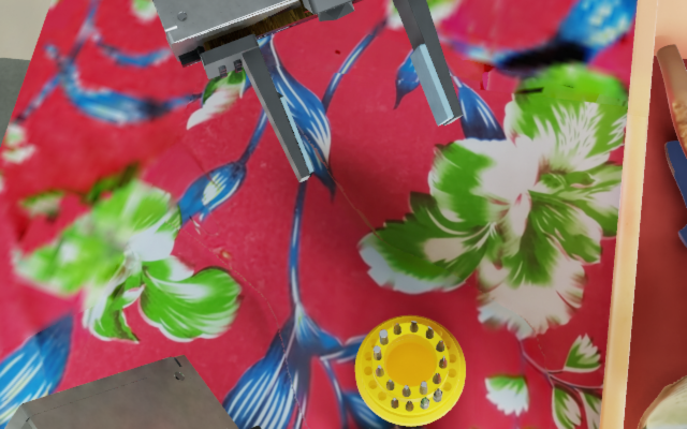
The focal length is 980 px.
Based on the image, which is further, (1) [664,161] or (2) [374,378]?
(1) [664,161]

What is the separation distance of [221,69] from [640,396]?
0.258m

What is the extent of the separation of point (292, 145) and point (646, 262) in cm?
19.3

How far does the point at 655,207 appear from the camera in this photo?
51.5cm

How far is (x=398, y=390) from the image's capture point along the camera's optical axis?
472 mm

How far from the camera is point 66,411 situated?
13.94 inches

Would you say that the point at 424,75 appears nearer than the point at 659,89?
Yes

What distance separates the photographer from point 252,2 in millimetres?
457

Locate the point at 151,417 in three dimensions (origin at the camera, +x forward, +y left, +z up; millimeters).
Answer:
(376, 73, -78)

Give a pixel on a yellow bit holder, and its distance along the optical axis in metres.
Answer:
(424, 348), 0.492 metres

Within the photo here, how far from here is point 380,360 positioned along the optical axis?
0.479m

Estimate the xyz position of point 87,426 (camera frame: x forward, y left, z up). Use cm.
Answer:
(35.5, 9.3, -7.7)

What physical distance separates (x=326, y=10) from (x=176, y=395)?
0.586ft

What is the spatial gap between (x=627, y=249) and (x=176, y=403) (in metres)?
0.211

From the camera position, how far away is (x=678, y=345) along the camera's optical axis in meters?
0.487

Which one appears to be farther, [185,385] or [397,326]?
[397,326]

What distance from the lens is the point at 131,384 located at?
38.2 centimetres

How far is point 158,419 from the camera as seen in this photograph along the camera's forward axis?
377 millimetres
